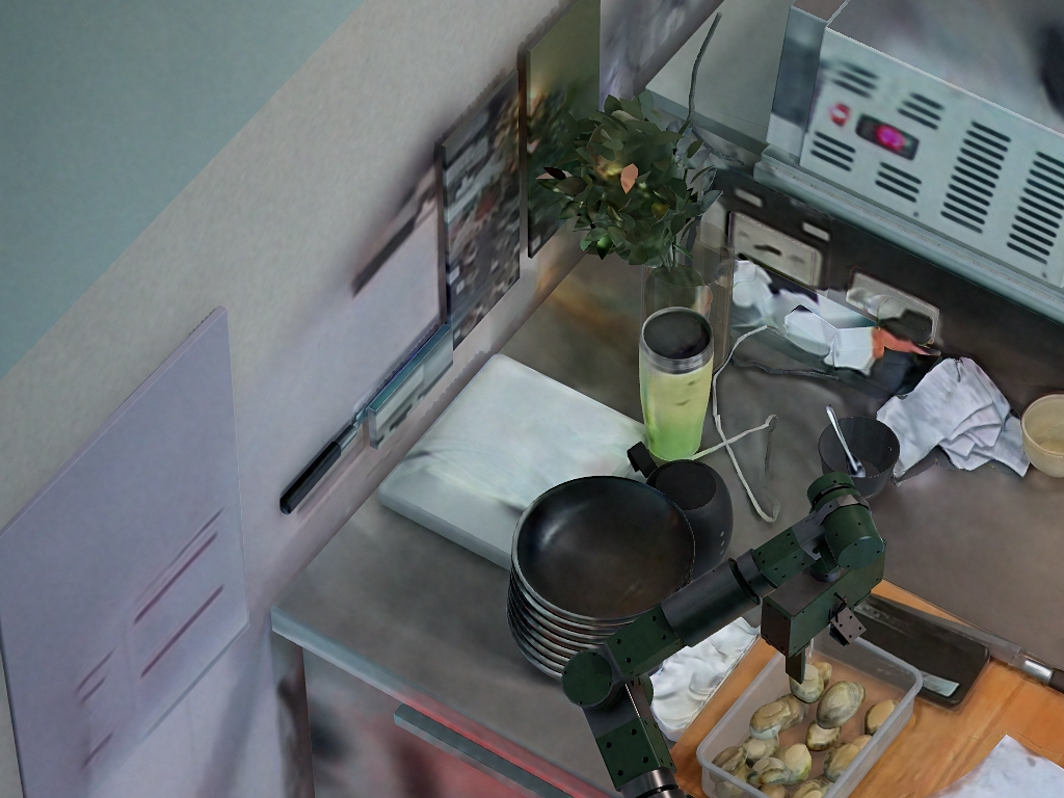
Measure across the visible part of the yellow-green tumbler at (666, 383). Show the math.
True span ≈ 8.4 cm
Endpoints: (640, 383), (710, 383)
Apparent span = 710 - 640 = 70 px
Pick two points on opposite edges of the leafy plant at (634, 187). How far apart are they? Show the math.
True span ≈ 18.3 cm
Endpoints: (612, 252), (660, 114)
Apparent span = √((660 - 612)² + (252 - 114)²) = 146 px
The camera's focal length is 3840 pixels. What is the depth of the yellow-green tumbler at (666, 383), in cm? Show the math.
Distance = focal length · true span / apparent span = 3840 · 8.4 / 70 = 460.8 cm
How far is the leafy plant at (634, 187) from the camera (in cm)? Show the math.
Distance = focal length · true span / apparent span = 3840 · 18.3 / 146 = 481.3 cm
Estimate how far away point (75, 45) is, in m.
3.595
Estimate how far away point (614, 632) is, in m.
4.328
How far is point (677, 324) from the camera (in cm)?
456.9
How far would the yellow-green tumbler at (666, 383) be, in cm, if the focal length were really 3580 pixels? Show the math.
Distance = focal length · true span / apparent span = 3580 · 8.4 / 70 = 429.6 cm
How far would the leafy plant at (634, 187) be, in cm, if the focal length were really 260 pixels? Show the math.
Distance = focal length · true span / apparent span = 260 · 18.3 / 146 = 32.6 cm
